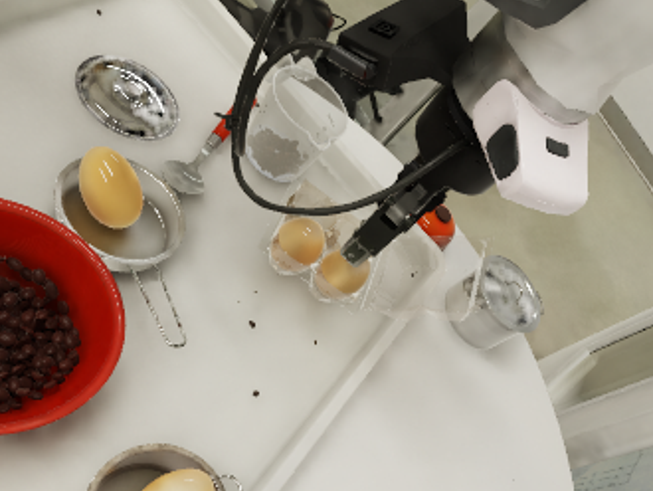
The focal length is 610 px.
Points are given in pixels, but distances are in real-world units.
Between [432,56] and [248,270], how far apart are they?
0.860 feet

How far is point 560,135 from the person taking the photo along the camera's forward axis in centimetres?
39.5

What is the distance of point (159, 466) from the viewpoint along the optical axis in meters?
0.443

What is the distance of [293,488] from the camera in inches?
19.62

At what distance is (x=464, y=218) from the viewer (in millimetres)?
2128

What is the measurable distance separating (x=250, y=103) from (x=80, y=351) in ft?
0.686

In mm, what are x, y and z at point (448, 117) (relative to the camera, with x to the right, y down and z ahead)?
(84, -81, 432)

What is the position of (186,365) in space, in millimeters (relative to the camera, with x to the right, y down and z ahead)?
(-113, 102, 504)

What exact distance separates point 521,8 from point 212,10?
1.460 feet

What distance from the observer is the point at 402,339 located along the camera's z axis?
2.156 feet

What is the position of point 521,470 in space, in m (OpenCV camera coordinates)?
(0.224, 0.257, 0.652)

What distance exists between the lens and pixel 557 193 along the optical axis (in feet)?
1.257

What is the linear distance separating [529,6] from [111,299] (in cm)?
31.7

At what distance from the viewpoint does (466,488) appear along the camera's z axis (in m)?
0.596

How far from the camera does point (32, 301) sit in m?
0.439

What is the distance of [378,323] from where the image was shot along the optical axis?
64.1cm
